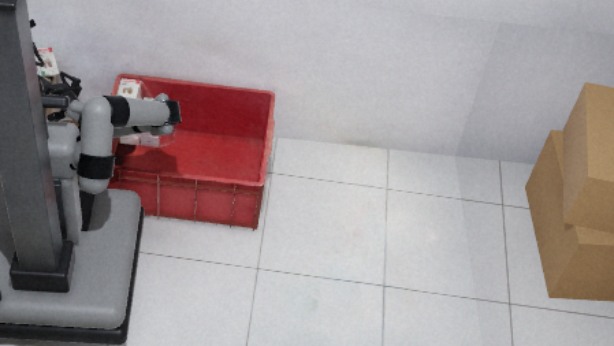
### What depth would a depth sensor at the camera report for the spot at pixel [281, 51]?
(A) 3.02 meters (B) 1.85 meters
A

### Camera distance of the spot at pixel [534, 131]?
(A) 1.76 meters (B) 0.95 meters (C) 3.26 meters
C

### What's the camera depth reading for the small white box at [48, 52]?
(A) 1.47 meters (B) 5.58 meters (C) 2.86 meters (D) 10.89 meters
C

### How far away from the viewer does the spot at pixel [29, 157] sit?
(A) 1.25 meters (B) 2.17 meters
B

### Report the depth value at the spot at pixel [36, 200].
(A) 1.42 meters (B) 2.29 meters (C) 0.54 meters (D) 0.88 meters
B

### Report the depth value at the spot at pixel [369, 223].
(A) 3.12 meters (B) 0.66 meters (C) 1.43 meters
A

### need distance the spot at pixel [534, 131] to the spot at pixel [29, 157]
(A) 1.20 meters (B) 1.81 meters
B

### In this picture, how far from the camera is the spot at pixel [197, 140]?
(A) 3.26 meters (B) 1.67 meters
A

